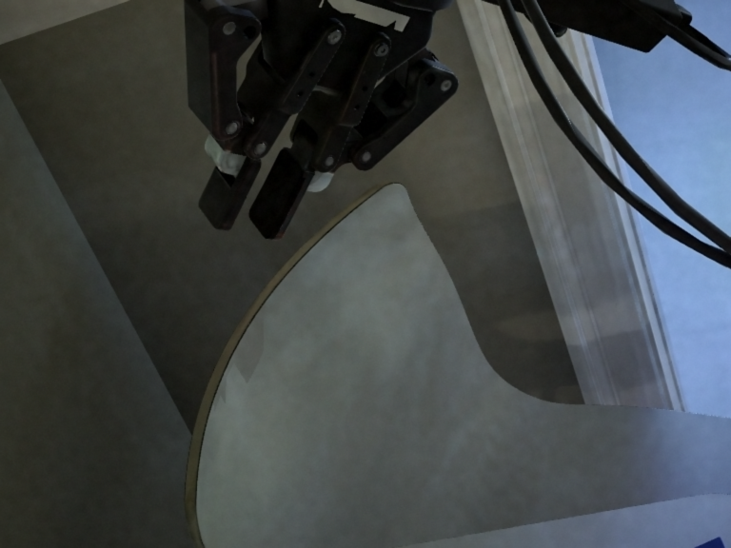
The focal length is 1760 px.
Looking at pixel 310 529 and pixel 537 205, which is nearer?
pixel 310 529

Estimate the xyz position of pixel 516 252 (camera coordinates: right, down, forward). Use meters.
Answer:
(0.167, -0.024, 1.945)

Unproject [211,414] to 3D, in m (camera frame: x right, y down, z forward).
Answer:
(-0.140, 0.128, 1.607)

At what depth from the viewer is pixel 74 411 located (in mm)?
1851

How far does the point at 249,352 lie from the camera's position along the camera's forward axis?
167.6cm

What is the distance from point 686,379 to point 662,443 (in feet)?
2.384

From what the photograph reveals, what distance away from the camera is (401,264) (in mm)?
1827

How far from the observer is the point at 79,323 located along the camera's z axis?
190.6 cm

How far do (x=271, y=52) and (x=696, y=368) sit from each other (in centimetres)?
191.6

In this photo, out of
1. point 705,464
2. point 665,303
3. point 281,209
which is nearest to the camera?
point 281,209

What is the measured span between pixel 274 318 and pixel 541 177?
0.343 m

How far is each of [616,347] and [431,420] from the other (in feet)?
0.949

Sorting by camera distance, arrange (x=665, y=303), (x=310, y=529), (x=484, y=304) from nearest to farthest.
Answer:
(x=310, y=529), (x=484, y=304), (x=665, y=303)

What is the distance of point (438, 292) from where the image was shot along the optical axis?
6.108 feet

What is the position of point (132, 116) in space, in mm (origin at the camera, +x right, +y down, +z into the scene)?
(-244, -165, 1848)

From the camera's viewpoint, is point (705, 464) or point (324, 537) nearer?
point (324, 537)

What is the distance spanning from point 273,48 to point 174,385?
1426 mm

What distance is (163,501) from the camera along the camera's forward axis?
204.4 centimetres

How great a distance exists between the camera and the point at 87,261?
6.424 ft

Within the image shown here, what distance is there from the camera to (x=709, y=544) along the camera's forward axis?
1.242m

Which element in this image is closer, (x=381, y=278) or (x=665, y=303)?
(x=381, y=278)

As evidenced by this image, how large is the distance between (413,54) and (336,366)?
1.022 meters

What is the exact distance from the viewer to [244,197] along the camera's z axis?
755 mm
